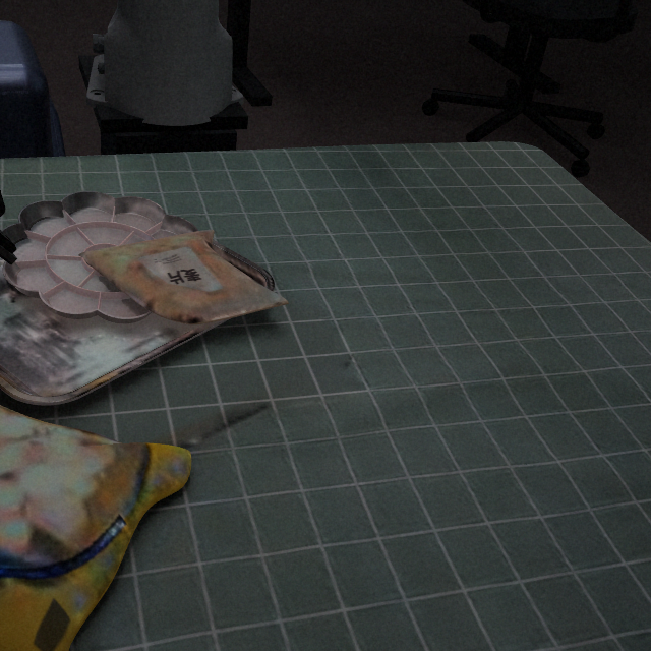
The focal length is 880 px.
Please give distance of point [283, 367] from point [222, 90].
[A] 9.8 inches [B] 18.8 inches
B
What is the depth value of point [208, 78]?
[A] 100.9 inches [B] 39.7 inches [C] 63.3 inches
B
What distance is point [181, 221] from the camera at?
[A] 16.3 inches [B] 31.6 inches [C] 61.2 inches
B
